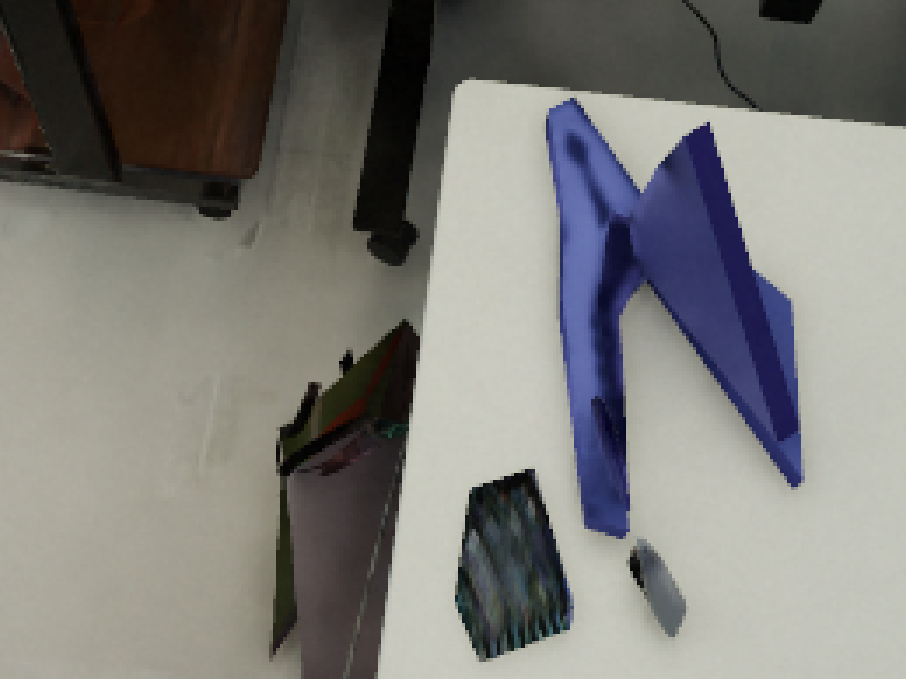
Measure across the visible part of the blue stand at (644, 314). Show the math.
Real span ≈ 17.2 cm
Edge pixels: (560, 321), (793, 304)
Span in the image = √((793 - 560)² + (321 - 304)²) = 234 px
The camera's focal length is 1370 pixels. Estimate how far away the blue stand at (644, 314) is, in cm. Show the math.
Depth = focal length × real span / span in the image = 1370 × 17.2 / 234 = 100.7 cm
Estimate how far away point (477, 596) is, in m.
0.929
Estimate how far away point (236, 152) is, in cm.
189.7
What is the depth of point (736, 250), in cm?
89.3
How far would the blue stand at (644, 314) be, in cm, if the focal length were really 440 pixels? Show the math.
Depth = focal length × real span / span in the image = 440 × 17.2 / 234 = 32.3 cm
